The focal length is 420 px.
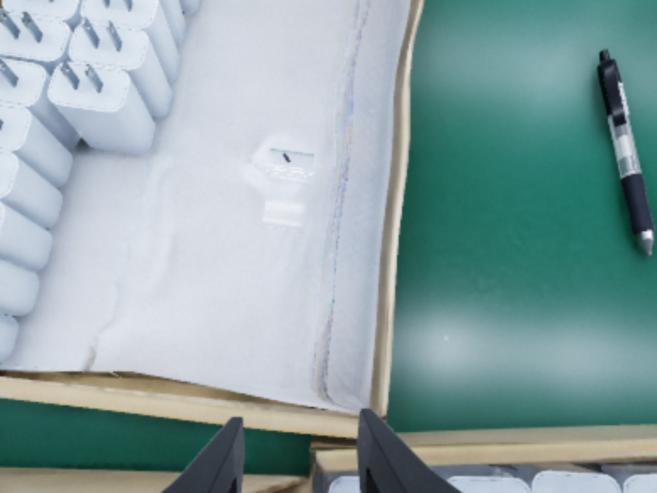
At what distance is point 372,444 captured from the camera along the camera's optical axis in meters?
0.088

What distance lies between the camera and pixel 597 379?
249 mm

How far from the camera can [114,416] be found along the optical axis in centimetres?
22.0

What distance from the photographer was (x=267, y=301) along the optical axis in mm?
245

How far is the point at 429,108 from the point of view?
30.0 centimetres

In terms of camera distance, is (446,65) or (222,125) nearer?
(222,125)

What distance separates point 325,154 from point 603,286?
0.634 feet

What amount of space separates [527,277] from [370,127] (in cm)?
13.8

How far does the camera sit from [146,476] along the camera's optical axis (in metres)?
0.159

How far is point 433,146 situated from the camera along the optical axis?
29.1cm

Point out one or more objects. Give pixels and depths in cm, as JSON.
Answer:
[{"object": "white charger plug", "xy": [85, 102], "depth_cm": 22.8}]

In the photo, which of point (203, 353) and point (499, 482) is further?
point (203, 353)

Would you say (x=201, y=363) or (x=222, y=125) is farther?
(x=222, y=125)

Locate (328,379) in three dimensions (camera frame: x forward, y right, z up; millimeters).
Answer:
(232, -1, -77)

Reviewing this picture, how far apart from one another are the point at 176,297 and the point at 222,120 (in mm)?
120

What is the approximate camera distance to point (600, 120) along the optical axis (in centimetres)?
30.8

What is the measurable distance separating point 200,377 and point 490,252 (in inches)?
7.58

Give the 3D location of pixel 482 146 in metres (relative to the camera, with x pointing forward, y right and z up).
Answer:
(0.294, 0.101, 0.064)
